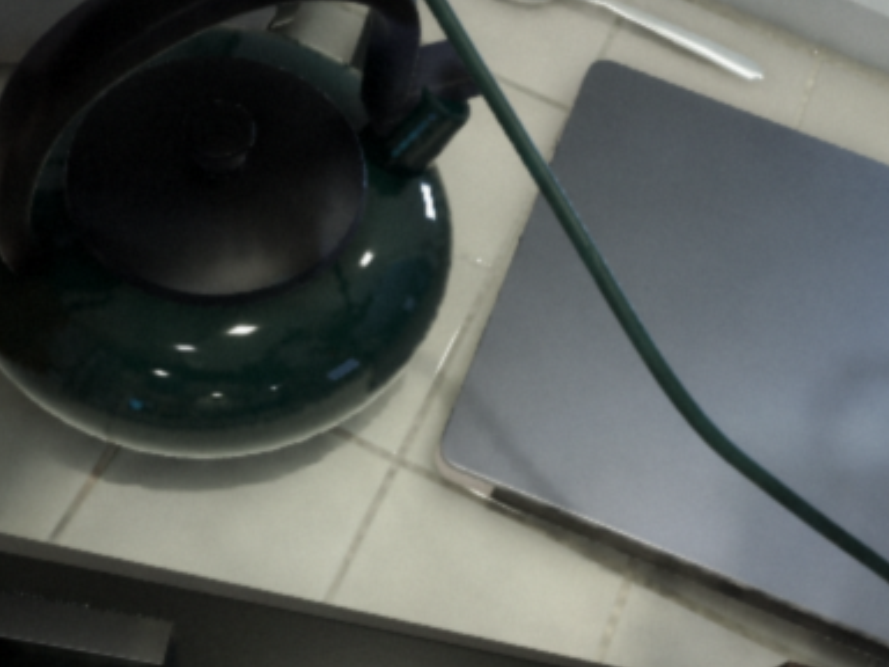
the kettle lid width: 11.8 centimeters
camera depth of the kettle lid: 47.6 centimeters
range the dark green kettle seen at (x=380, y=290) to the kettle lid seen at (x=244, y=209): 6.3 centimeters
the dark green kettle seen at (x=380, y=290) depth: 49.2 centimeters
